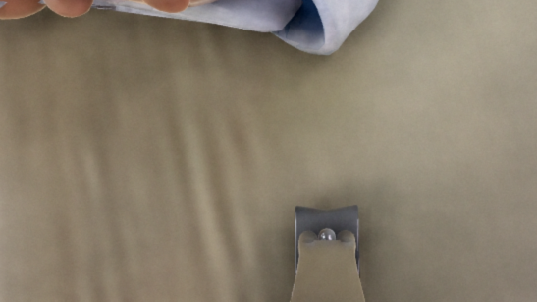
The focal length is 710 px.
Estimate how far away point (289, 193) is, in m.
0.129
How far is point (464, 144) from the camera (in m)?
0.132
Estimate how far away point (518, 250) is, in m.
0.124
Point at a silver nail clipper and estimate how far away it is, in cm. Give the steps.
Position in the image: (317, 255)
Edges: (294, 253), (359, 253)
Size in the image = 359 − 294 = 65 px
Actual size ≈ 1.0 cm
Depth = focal length × actual size ÷ size in the image = 710 × 1.0 ÷ 65 = 10.9 cm
